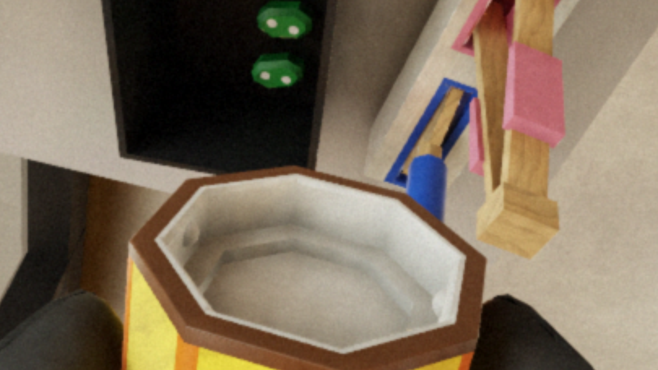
Camera-wise, point 145,150 or point 458,34, which is closer?
=> point 458,34
What's the distance to the blue handled utensil near 429,180 from the camera position?
=> about 301 mm
Looking at this photo, what's the depth of point 2,23?
=> about 359 mm
Quick check: how far is the blue handled utensil near 429,180 from point 317,30?
=> about 80 mm
Depth of point 317,30 from the viewer?
=> about 328 mm
Point 484,52 and point 41,221: which is further from the camera?
=> point 41,221
please estimate depth for point 439,268
=> about 117 mm
What is the direct line distance between point 41,221 and point 2,23?
=> about 1266 mm
